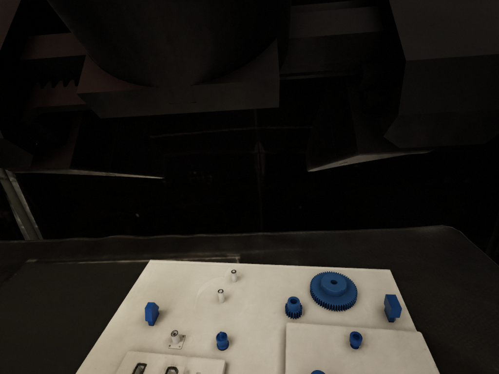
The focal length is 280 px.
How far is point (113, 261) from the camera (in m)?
0.486
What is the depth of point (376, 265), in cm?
43.6
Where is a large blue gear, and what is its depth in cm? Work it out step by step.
Position in the image: (344, 292)
Edge pixels: (330, 310), (336, 273)
Span in the image = √((336 - 330)² + (310 - 273)²) = 37 px
Physical span ≈ 5.1 cm
Depth = focal length × physical span / span in the image = 280 × 5.1 / 37 = 38.6 cm
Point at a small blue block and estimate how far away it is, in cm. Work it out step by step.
Position in the image: (152, 307)
Edge pixels: (152, 302), (152, 325)
Span in the image = 325 - 302 = 23 px
Physical span ≈ 3.0 cm
Depth = focal length × physical span / span in the image = 280 × 3.0 / 23 = 36.5 cm
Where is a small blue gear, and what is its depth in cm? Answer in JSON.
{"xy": [294, 309], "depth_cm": 34.9}
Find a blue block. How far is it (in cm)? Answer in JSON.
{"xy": [394, 304], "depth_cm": 33.2}
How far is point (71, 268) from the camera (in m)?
0.478
